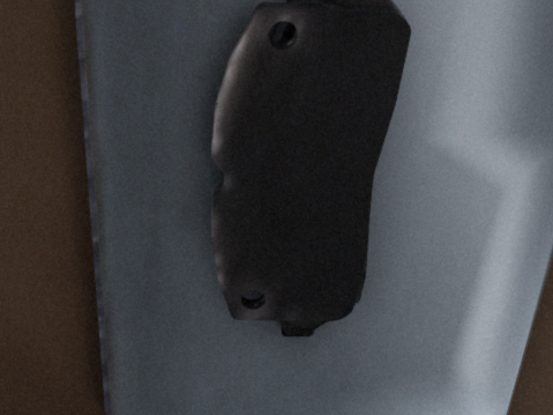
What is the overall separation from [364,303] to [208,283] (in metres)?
0.049

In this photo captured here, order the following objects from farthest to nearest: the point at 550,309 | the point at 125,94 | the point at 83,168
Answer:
the point at 550,309, the point at 83,168, the point at 125,94

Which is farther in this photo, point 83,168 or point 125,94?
point 83,168

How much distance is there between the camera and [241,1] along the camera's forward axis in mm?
213

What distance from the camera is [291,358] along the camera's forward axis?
0.277 metres

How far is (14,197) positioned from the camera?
0.254 meters

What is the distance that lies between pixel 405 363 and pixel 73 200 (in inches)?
4.74

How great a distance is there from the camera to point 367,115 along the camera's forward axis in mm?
205

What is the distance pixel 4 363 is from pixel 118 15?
0.140 meters

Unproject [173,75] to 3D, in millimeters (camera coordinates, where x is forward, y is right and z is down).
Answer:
(222, -27, -35)

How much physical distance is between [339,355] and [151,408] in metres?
0.066

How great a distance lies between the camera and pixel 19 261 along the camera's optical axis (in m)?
0.266

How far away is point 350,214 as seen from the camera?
0.219m

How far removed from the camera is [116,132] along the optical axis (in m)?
0.229

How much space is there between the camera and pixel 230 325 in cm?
26.7

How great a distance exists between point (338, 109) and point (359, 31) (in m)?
0.019

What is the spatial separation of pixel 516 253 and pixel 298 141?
0.300 feet

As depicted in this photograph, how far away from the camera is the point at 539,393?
317mm

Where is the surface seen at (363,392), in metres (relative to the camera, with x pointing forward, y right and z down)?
(0.287, 0.029, 0.062)

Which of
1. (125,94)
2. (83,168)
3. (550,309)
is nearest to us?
(125,94)

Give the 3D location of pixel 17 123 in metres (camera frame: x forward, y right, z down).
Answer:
(0.241, -0.075, -0.025)
